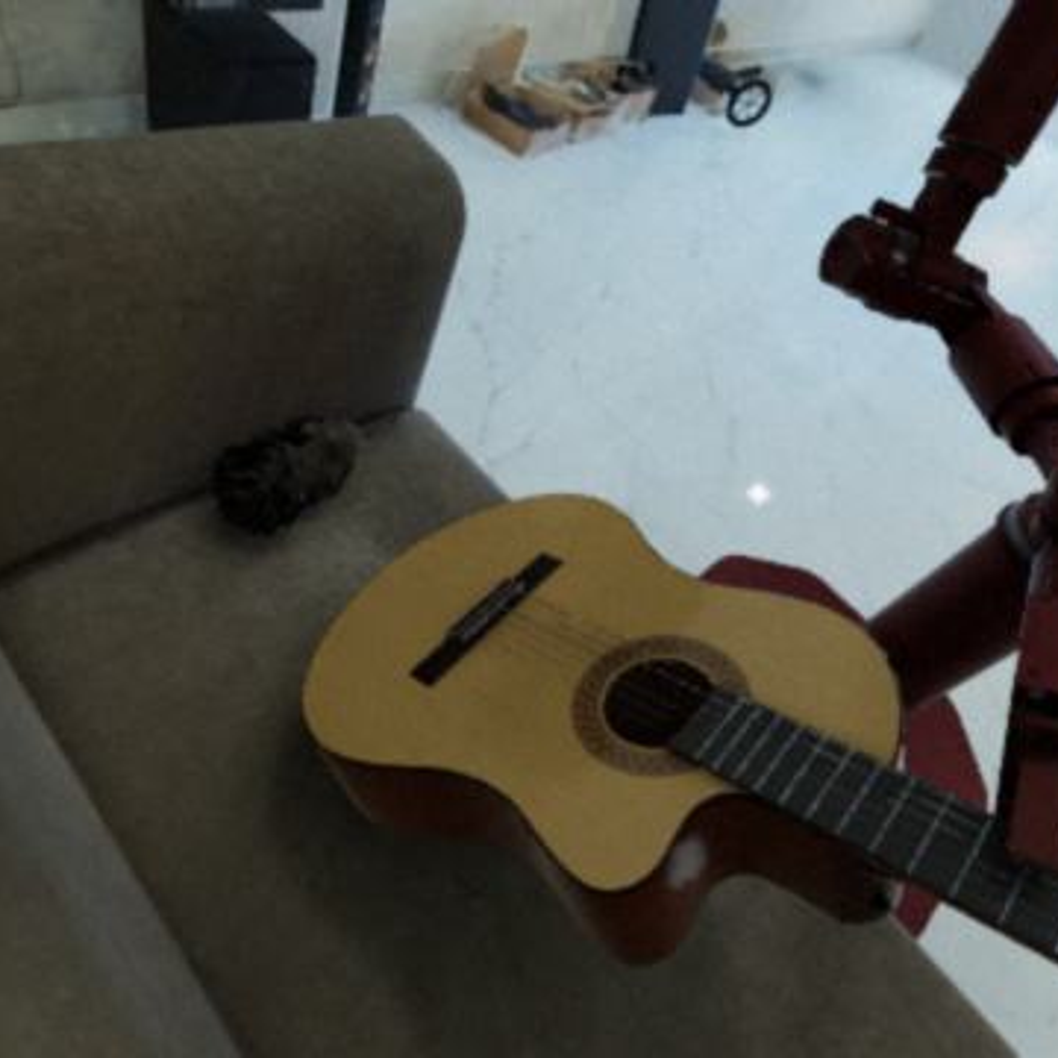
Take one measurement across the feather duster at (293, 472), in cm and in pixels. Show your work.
Actual span ~ 20.1 cm
Edges: (215, 506), (364, 442)
Apparent span = sqrt((364 - 215)**2 + (506 - 442)**2) = 162 px
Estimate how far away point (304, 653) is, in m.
0.81
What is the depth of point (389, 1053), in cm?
62.5
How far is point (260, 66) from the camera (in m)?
1.72
